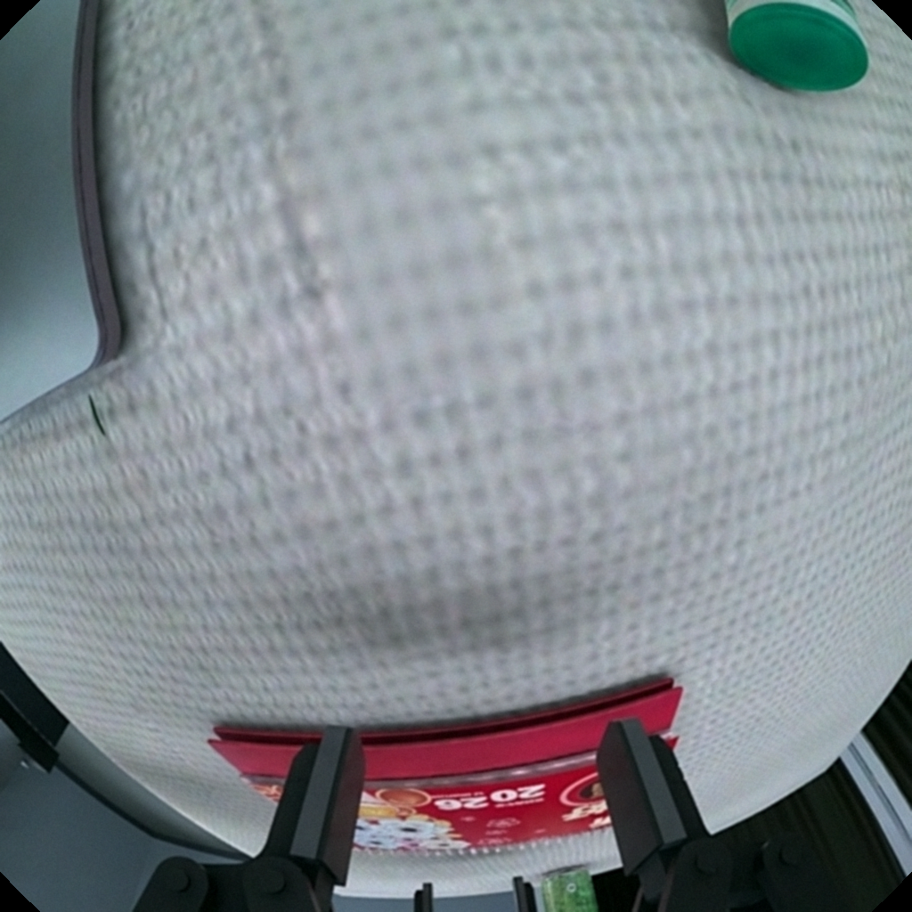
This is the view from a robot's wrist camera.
**Current distance from fingertips to the spot at pixel (87, 568)? Round it.**
About 0.15 meters from the spot at pixel (87, 568).

**you're the gripper. is the spot at pixel (578, 624) less than 0.08 meters from your fingertips? Answer yes or no.**
Yes.

**Is the spot at pixel (248, 162) beyond where the jaws end up after a 0.015 meters advance along their pointing direction? Answer yes or no.**
Yes.

**how far should the hand go to the side and up or down to be in front of the spot at pixel (248, 162)
Round it.**
I'd say 0.06 meters to the left and 0.14 meters up.

